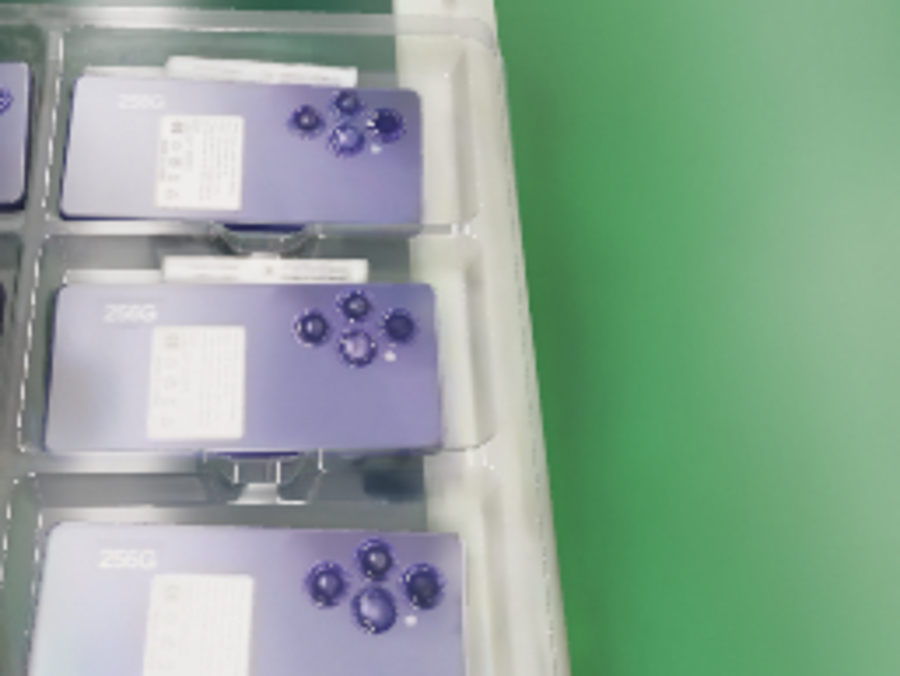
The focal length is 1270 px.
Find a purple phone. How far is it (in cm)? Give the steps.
Pixel: (141, 348)
Edge pixels: (45, 371), (441, 371)
Span in the image = 441 - 45 = 396 px
True span ≈ 16.4 cm
Depth = focal length * true span / span in the image = 1270 * 16.4 / 396 = 52.6 cm
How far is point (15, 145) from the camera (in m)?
0.57
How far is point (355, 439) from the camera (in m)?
0.52
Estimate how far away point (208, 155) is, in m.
0.58
